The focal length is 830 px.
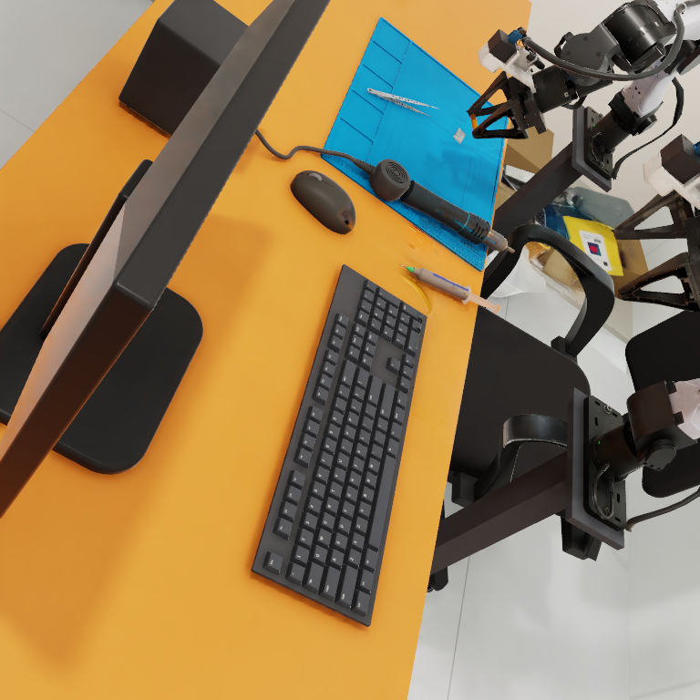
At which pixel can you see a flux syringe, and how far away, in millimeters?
(462, 291), 1173 millimeters

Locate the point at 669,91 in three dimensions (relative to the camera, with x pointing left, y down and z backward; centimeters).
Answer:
(-110.1, -89.0, -285.8)

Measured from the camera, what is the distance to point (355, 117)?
127.2cm

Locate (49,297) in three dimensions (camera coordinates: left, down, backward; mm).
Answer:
(291, -51, -803)

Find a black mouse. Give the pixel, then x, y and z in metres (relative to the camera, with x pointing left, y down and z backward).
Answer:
[324, 190], at (0.034, -0.209, -1.088)

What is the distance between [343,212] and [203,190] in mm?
652

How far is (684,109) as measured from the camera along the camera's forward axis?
2.89m

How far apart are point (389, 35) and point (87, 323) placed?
119.6 centimetres

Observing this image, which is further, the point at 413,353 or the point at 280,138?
the point at 280,138

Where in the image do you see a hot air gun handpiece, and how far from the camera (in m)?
[396, 183], 1.178 m

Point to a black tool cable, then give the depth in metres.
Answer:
(334, 154), 1.169 metres

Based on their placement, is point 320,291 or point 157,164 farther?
point 320,291

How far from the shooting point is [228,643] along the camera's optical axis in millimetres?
742

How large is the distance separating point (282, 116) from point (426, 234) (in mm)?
268

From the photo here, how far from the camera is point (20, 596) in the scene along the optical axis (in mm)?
665

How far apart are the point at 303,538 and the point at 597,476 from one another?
17.98 inches

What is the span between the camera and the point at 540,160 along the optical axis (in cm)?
265.7

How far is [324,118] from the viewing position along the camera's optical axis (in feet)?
4.03

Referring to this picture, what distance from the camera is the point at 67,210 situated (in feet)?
2.90

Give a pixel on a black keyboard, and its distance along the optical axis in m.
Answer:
(355, 422), 0.931 m

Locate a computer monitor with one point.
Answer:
(81, 382)

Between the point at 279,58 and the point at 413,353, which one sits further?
the point at 413,353

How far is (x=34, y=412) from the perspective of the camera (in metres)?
0.48
